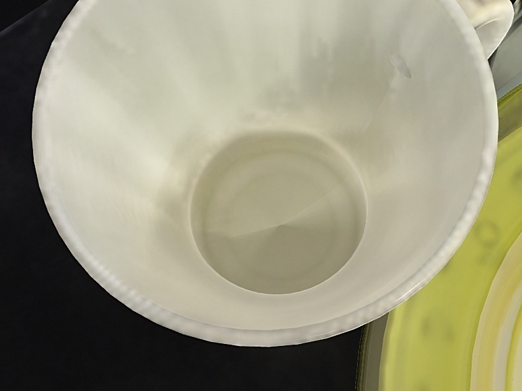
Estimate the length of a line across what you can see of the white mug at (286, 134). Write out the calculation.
True span ≈ 9.3 cm
Endpoints: (34, 103), (495, 161)
Apparent span = √((495 - 34)² + (161 - 103)²) = 465 px
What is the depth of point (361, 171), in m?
0.207
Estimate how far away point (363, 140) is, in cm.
19.7
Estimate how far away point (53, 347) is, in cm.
22.7
